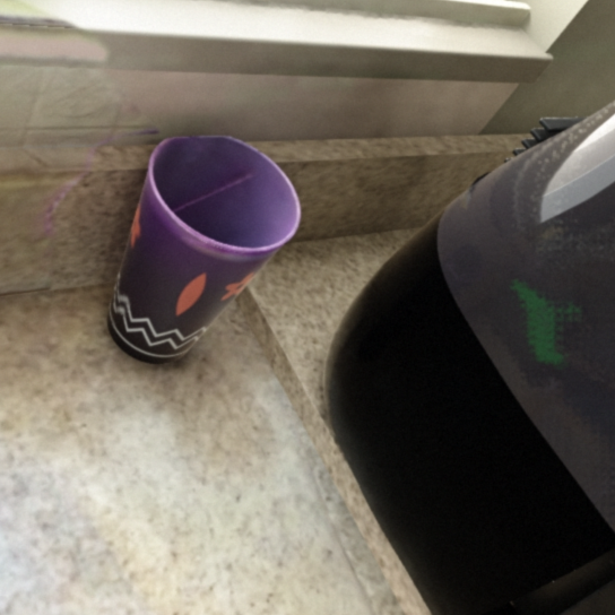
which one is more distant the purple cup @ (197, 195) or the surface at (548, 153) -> the purple cup @ (197, 195)
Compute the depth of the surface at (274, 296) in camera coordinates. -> ~54.9 centimeters
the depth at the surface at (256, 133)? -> ~48.8 centimeters
